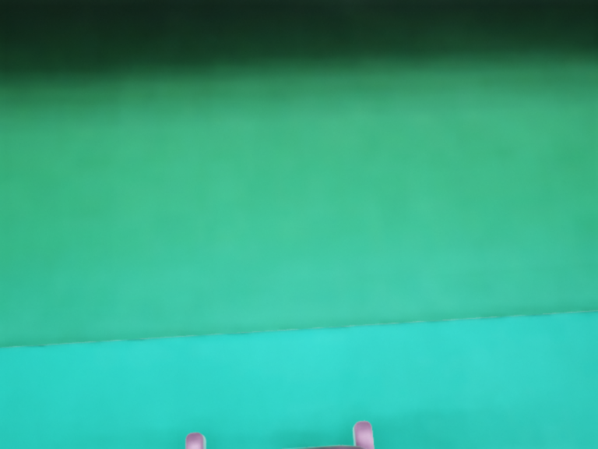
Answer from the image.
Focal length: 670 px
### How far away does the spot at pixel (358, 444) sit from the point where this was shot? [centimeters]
9.6

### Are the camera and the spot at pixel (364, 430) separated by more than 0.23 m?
No

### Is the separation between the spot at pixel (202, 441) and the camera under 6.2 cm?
No

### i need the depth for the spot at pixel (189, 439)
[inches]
3.8

